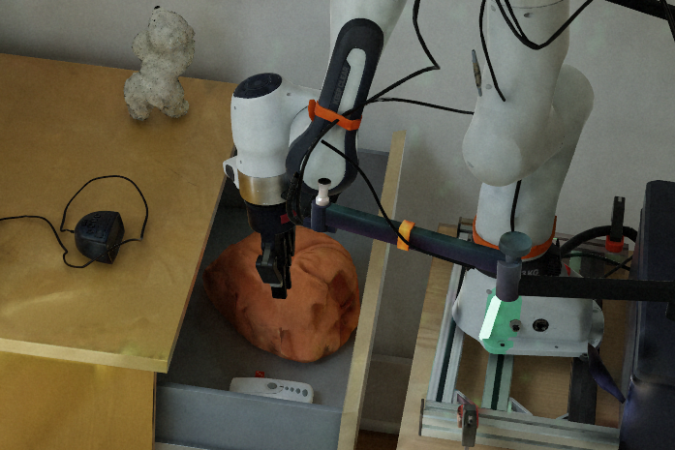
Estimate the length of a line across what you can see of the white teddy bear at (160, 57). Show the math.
Real size ≈ 16.2 cm
Endpoints: (155, 107), (165, 8)
Apparent size = √((165 - 155)² + (107 - 8)²) = 100 px
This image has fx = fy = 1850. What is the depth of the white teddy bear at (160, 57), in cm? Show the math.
Depth = focal length × real size / apparent size = 1850 × 16.2 / 100 = 299.7 cm
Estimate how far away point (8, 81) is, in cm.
318.5
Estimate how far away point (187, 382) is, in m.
2.941
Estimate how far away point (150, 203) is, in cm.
292.6
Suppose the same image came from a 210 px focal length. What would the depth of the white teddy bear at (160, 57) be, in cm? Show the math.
Depth = focal length × real size / apparent size = 210 × 16.2 / 100 = 34.0 cm
